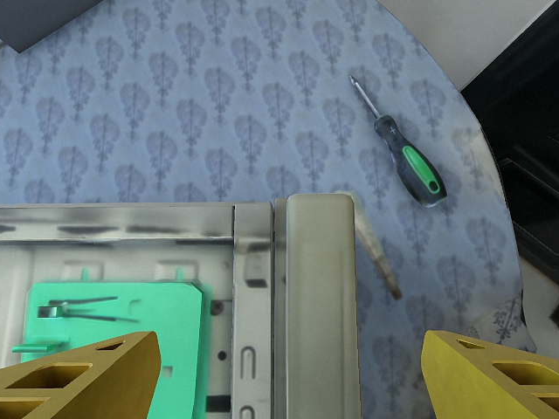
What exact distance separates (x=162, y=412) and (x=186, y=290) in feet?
0.175

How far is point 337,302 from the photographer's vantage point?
0.425 ft

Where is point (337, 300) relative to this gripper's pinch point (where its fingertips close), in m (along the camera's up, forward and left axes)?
(0.000, 0.041, -0.022)

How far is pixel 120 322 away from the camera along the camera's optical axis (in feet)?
0.463

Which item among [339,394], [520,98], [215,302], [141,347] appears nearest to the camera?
[141,347]

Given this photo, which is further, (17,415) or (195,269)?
(195,269)

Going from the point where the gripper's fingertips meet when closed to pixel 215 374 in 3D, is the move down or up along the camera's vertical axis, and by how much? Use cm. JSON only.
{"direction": "down", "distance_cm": 3.6}

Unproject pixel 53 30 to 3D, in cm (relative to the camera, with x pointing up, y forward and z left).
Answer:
(21.4, 36.5, 26.9)

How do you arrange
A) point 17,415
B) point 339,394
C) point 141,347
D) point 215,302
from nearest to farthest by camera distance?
point 17,415, point 141,347, point 339,394, point 215,302

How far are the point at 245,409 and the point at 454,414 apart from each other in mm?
88

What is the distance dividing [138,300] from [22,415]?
90mm

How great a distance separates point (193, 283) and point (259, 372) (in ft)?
0.165

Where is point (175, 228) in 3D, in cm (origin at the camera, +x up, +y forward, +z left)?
(-0.9, 14.5, 5.0)

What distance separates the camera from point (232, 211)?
146 millimetres

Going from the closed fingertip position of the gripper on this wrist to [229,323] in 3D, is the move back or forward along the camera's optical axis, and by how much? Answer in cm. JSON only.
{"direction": "forward", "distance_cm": 5.3}

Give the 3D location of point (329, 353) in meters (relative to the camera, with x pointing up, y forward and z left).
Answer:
(-0.061, 0.126, -0.021)

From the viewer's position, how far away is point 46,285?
146 millimetres

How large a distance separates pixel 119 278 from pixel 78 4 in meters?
0.379

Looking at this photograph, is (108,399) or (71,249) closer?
(108,399)

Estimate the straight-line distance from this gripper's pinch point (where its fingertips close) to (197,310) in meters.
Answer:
0.066

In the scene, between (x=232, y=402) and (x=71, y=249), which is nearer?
(x=232, y=402)

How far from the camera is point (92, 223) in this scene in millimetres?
148

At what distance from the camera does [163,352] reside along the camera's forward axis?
138 mm

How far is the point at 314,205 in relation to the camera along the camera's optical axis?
0.137 m

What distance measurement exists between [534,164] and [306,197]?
0.695 metres

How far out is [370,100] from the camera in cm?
31.4

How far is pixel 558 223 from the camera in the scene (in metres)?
0.701
